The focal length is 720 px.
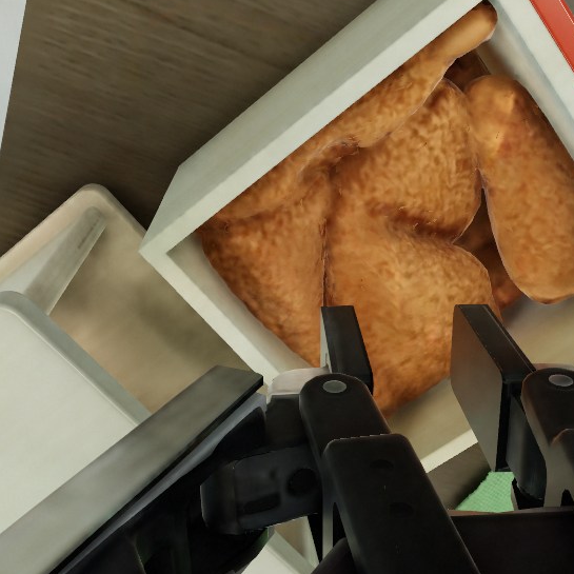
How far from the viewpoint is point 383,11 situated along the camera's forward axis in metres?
0.222

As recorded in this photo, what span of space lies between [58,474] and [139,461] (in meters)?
0.115

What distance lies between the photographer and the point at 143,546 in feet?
0.306

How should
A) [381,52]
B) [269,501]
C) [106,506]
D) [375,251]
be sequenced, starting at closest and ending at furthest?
[106,506]
[269,501]
[381,52]
[375,251]

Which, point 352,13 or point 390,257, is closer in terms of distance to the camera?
point 390,257

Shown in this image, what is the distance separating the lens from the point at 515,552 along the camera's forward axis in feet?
0.289

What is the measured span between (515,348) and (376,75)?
0.076m

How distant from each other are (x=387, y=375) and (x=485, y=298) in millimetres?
41

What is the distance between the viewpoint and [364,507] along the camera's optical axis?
86 mm

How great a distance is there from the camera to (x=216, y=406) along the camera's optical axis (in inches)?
4.34

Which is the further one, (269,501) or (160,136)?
(160,136)

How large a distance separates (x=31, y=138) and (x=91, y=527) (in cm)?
21.7

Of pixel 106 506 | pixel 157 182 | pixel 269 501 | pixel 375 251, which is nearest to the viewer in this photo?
pixel 106 506

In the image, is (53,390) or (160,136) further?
(160,136)

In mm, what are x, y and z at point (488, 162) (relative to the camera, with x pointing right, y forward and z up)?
(60, 215, 37)

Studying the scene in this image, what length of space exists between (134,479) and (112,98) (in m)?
0.201

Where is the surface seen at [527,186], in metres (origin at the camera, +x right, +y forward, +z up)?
(0.071, 0.214, 0.029)

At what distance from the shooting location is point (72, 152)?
0.274 meters

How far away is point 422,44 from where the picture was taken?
175 millimetres

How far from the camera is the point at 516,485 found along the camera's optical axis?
13.3cm

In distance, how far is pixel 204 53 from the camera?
259mm

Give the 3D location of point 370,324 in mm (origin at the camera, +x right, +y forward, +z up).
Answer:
(27, 233, -12)

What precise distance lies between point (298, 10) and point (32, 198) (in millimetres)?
123
